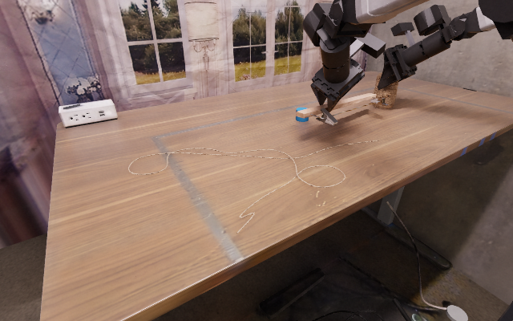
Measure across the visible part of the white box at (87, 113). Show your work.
Actual size ≈ 6.9 cm
Edges: (86, 102), (89, 124)
Size in the image = sqrt((89 - 86)^2 + (124 - 102)^2) = 22 px
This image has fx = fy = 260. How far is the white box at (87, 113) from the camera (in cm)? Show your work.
Depth = focal length * actual size / size in the image = 260 * 6.9 / 22 = 81.5 cm
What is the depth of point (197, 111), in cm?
87.6
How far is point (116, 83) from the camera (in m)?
0.836
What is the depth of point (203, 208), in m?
0.443
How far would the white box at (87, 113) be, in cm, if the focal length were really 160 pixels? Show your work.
Depth = focal length * actual size / size in the image = 160 * 6.9 / 22 = 50.2 cm
